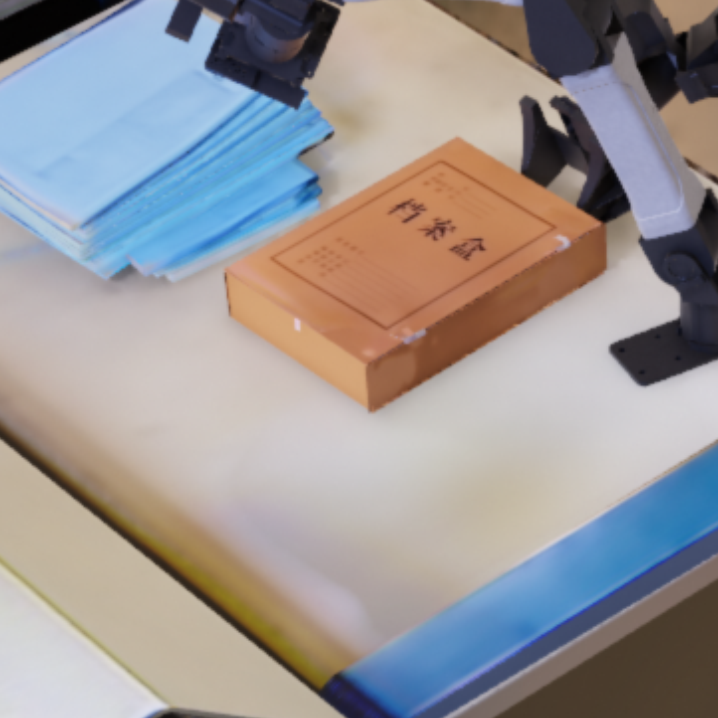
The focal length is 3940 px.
(1) distance camera the blue paper sheet at <187, 211>
No need to be exact.
Solution: 4.0 metres
(2) Hey, which is nearer the camera, the point at <128, 695> or the brown cardboard file box at <331, 263>?
Solution: the point at <128, 695>
(3) From this vantage point, how far off is the point at <84, 36>? No need to be exact.
Solution: 4.1 metres
(4) Is the point at <707, 0> nearer to the camera than the point at <325, 707>, or the other way round?
Solution: the point at <325, 707>
(5) Could you estimate how far the point at <370, 341> is from the camera? No need to be exact.
Solution: 3.8 metres
